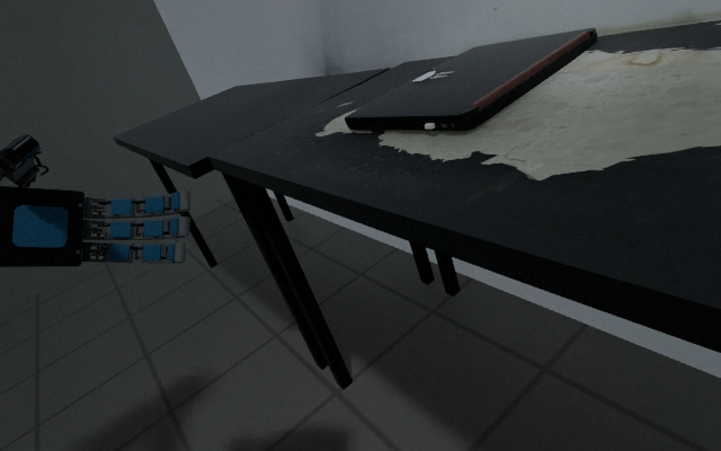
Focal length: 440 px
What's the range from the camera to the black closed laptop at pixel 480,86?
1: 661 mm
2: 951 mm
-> 1
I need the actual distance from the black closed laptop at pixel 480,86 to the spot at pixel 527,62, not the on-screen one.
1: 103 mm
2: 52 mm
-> 1
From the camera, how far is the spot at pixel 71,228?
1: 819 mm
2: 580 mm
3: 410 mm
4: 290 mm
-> 2
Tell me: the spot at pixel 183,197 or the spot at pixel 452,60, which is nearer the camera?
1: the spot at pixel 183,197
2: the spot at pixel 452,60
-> 1
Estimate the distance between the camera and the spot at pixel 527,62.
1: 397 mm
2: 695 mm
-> 2
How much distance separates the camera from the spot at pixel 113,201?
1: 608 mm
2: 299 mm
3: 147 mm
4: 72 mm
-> 1
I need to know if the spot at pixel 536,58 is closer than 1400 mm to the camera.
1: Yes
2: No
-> 1
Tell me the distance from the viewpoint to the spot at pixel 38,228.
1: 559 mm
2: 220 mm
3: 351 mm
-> 1
